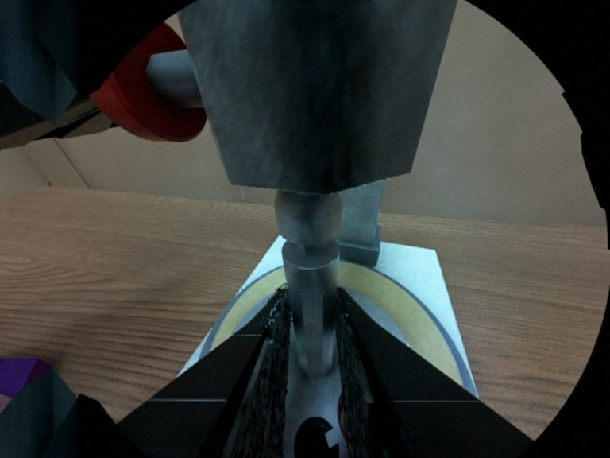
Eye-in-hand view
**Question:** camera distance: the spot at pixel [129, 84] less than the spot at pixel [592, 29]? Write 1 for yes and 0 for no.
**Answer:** 0

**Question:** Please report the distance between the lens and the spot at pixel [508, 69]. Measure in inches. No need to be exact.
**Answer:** 10

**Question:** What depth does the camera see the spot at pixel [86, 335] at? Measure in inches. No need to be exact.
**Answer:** 8

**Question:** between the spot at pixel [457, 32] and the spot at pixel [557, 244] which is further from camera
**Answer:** spot at pixel [557, 244]

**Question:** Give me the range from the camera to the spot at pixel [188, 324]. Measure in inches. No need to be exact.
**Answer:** 9

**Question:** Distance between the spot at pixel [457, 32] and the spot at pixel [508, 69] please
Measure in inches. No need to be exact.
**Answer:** 3

